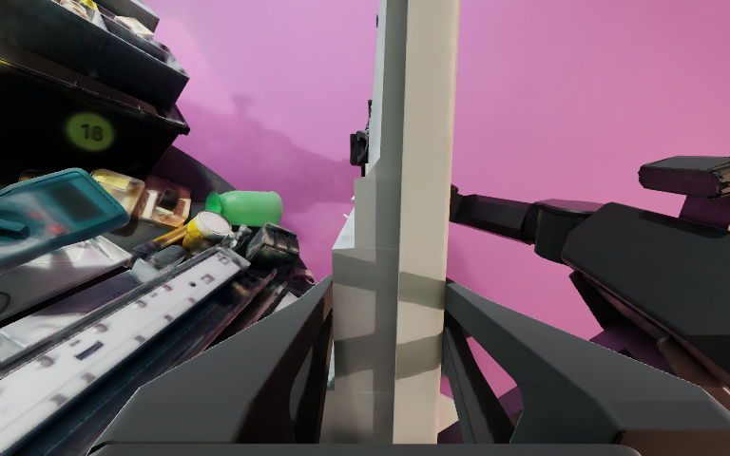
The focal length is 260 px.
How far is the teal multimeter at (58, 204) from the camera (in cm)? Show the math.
Real size ≈ 7.1 cm
Edge pixels: (53, 173), (65, 245)
Size in the image = √((65 − 53)² + (245 − 173)²) = 73 px
Distance = focal length × real size ÷ size in the image = 260 × 7.1 ÷ 73 = 25.3 cm
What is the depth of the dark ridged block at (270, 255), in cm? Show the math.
Real size ≈ 9.3 cm
Edge pixels: (264, 272), (282, 227)
Size in the image = √((282 − 264)² + (272 − 227)²) = 48 px
Distance = focal length × real size ÷ size in the image = 260 × 9.3 ÷ 48 = 50.4 cm
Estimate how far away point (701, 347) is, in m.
0.232
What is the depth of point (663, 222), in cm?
32.8
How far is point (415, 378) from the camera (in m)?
0.100
